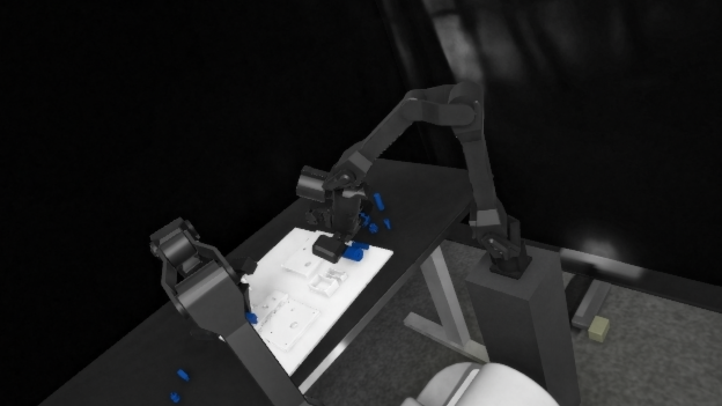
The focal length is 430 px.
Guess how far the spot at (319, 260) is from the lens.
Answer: Around 110.0 cm
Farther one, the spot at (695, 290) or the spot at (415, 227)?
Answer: The spot at (695, 290)
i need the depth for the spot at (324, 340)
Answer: Around 89.5 cm
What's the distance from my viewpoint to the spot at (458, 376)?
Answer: Around 132.8 cm
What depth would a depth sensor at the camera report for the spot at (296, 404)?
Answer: Around 57.8 cm
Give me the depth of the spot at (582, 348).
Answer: Around 157.7 cm
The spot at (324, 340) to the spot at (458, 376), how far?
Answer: Around 63.0 cm
